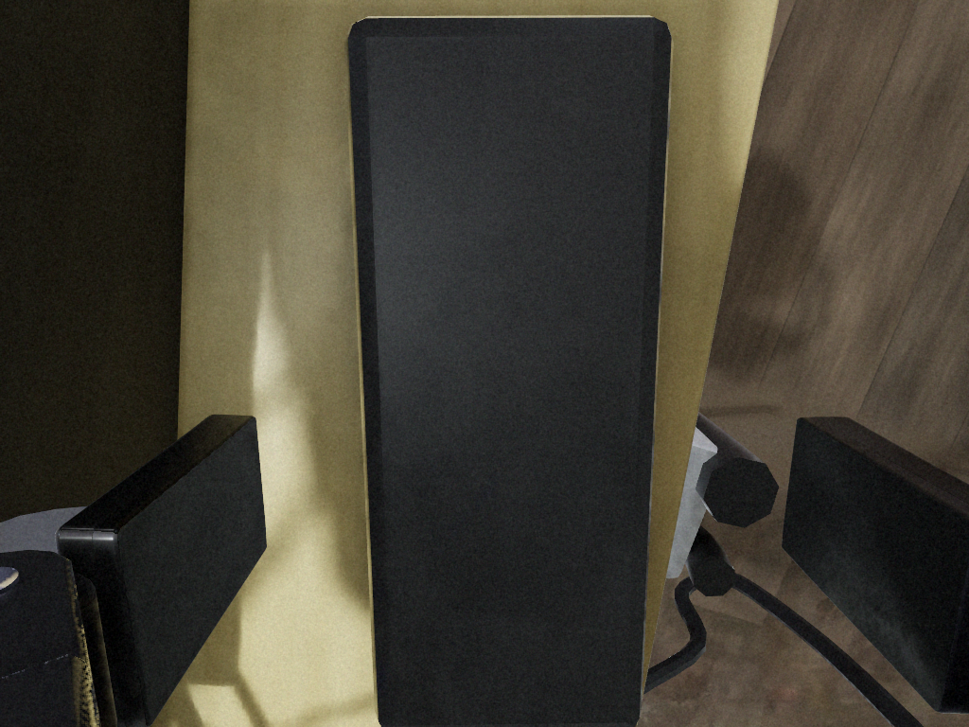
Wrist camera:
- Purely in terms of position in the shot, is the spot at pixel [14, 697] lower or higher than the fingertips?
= lower
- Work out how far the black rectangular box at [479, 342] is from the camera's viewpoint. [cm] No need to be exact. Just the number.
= 13
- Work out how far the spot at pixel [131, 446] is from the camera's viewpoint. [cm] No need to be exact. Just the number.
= 14
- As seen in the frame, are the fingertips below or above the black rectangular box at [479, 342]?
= below
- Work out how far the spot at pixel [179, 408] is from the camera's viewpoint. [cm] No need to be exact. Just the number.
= 17
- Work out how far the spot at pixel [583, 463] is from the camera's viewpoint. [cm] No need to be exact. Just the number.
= 14
